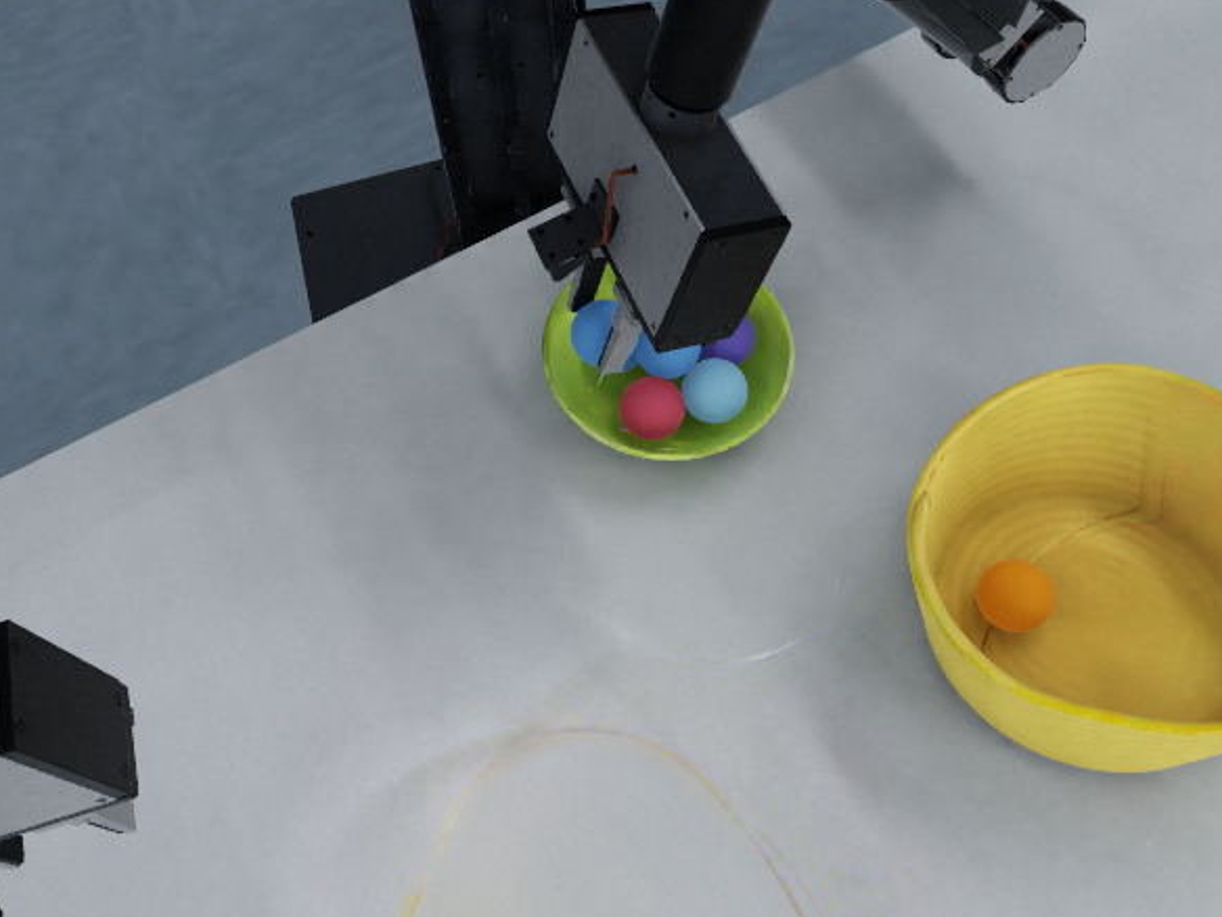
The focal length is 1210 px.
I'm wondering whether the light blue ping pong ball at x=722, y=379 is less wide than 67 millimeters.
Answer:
Yes.
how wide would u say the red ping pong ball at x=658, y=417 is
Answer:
roughly 39 millimeters
